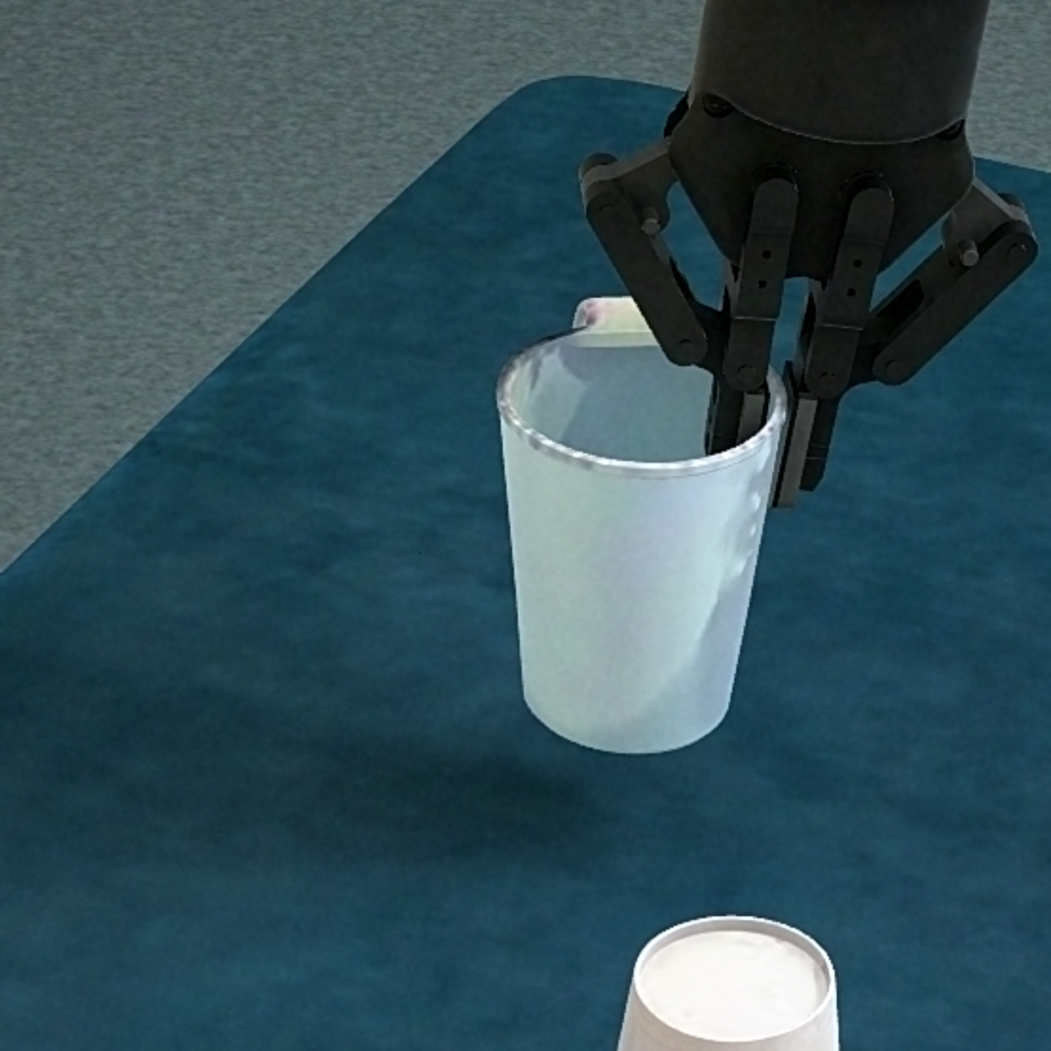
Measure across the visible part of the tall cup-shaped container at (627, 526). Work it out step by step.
Physical size ≈ 7.2 cm
Opposite edges: (508, 503), (758, 551)
Size in the image = √((758 − 508)² + (551 − 503)²) = 255 px
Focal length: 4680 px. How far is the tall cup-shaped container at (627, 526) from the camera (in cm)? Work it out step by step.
Depth = focal length × physical size / size in the image = 4680 × 7.2 / 255 = 132.1 cm
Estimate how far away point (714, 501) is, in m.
1.285
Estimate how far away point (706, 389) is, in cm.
134.0
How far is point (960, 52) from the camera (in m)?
1.235
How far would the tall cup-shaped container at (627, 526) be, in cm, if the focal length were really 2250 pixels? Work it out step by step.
Depth = focal length × physical size / size in the image = 2250 × 7.2 / 255 = 63.5 cm
